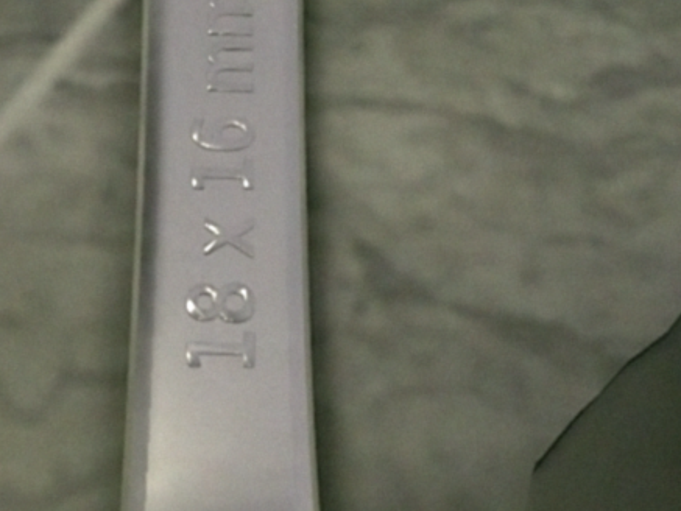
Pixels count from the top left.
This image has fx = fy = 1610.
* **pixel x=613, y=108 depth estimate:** 0.15 metres
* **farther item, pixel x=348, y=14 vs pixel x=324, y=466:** pixel x=348, y=14
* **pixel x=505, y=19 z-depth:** 0.16 metres
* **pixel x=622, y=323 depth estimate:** 0.14 metres
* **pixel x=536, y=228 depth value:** 0.14 metres
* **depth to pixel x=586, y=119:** 0.15 metres
